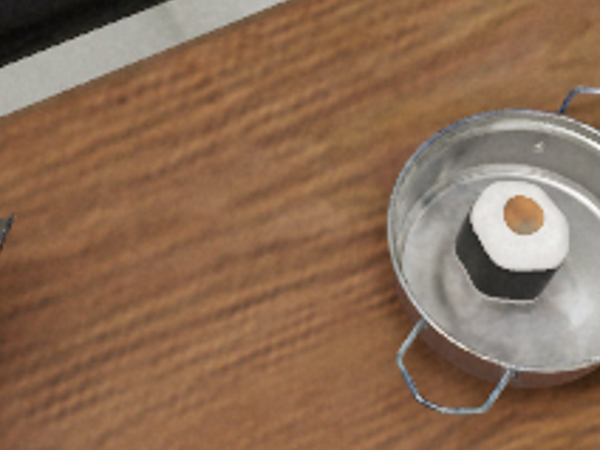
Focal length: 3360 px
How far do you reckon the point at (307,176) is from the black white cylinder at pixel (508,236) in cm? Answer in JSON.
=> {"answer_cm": 8}
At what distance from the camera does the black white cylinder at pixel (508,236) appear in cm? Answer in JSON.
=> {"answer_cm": 115}
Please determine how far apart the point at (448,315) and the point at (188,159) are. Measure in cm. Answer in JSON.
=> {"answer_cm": 11}
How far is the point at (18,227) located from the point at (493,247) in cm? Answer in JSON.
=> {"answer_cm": 17}
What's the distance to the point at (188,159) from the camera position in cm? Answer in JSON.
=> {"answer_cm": 119}
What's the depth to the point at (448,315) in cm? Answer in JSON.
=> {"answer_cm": 117}
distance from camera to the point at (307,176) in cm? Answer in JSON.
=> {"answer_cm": 119}
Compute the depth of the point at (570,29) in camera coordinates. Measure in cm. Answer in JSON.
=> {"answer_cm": 124}
